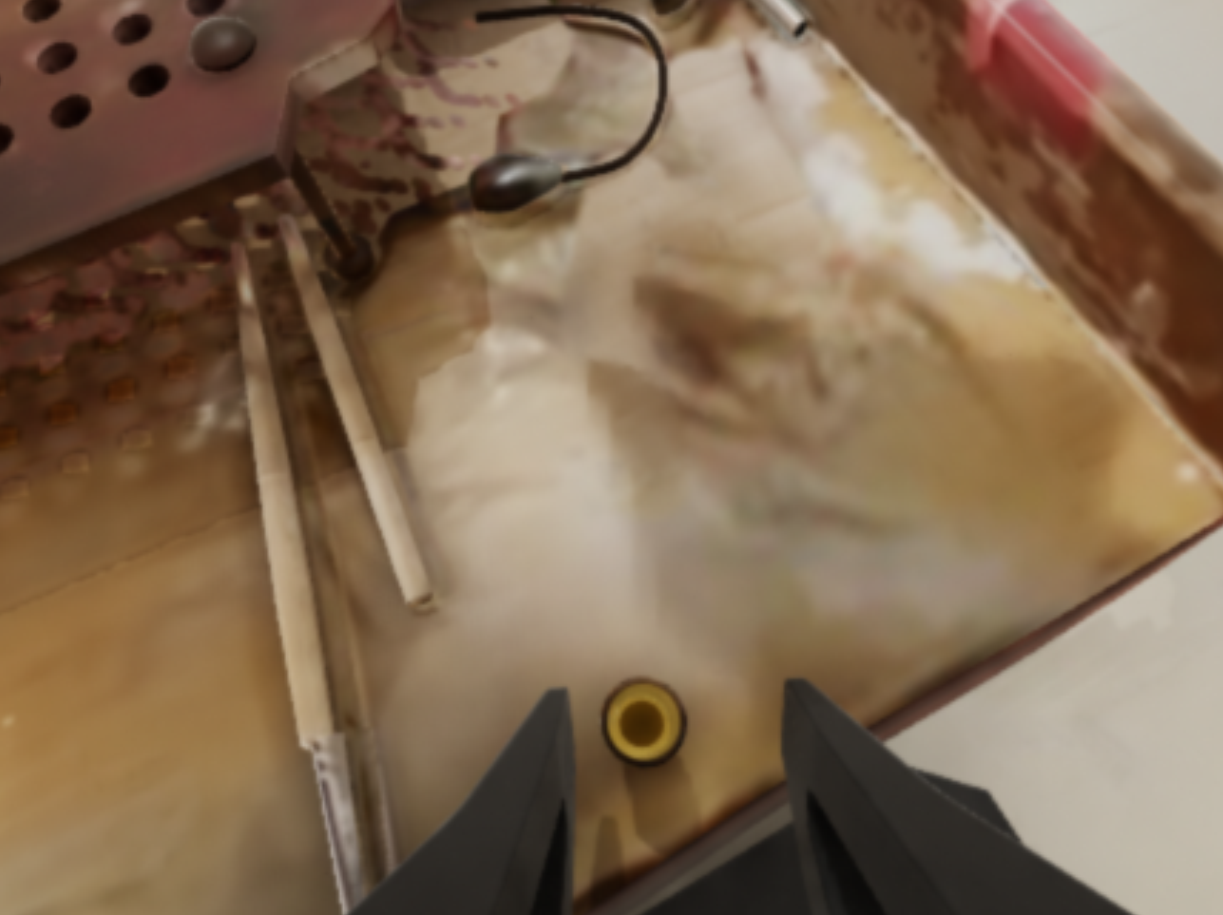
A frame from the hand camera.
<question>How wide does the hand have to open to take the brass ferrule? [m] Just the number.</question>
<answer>0.013</answer>
